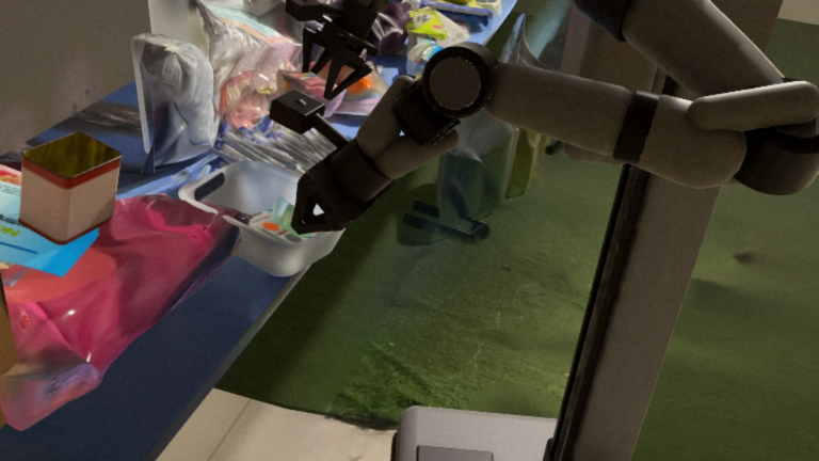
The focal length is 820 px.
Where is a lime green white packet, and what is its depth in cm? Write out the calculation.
Position in the image: (439, 28)
Edge pixels: (408, 16), (467, 38)
Size in pixels = sqrt((467 - 408)^2 + (38 - 16)^2) = 63 px
Physical size ≈ 14.6 cm
Distance from the camera = focal length * physical size / size in pixels = 820 * 14.6 / 63 = 190.0 cm
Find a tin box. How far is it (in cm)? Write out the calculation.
Position in the image: (68, 201)
Edge pixels: (66, 244), (73, 132)
Size in pixels = sqrt((73 - 66)^2 + (244 - 132)^2) = 112 px
Physical size ≈ 14.4 cm
Distance from the camera = focal length * physical size / size in pixels = 820 * 14.4 / 112 = 105.4 cm
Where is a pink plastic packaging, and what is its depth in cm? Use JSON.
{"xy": [50, 322], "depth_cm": 88.6}
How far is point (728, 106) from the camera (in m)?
0.672
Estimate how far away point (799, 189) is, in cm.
71.8
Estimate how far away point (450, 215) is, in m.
2.665
